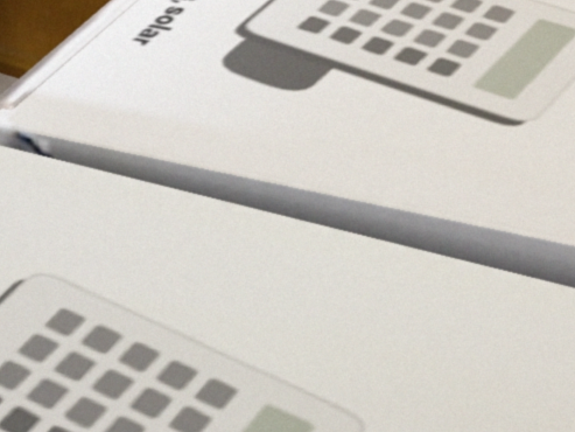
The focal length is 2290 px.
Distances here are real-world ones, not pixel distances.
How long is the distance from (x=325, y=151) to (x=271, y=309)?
0.05 m

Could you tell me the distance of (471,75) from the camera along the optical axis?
45.6 centimetres

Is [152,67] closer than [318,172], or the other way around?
[318,172]

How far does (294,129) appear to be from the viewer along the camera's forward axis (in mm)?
441

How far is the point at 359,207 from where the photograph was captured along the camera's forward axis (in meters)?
0.42

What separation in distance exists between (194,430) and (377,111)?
103 millimetres

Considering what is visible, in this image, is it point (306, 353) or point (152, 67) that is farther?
point (152, 67)

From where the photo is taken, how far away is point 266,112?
1.463ft

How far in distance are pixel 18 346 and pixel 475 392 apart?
7.7 centimetres

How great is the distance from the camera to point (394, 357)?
1.240 ft

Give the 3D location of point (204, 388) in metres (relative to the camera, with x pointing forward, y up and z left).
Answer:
(0.373, -0.028, 0.013)

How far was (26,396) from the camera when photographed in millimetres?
372

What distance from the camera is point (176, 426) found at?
14.35 inches

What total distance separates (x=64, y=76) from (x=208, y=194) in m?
0.05

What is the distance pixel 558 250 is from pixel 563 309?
21mm

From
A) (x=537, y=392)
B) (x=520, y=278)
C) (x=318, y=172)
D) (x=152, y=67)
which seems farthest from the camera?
(x=152, y=67)

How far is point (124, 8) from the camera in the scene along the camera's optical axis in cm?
48.4

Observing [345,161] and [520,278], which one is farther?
[345,161]

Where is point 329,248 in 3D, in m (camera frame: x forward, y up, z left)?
(0.406, -0.006, -0.007)

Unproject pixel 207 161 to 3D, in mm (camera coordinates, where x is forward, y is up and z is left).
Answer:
(431, 10, 15)

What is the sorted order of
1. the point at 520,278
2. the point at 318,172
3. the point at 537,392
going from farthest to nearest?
the point at 318,172
the point at 520,278
the point at 537,392

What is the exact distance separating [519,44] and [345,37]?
3.6 centimetres

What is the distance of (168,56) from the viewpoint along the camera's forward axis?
466mm
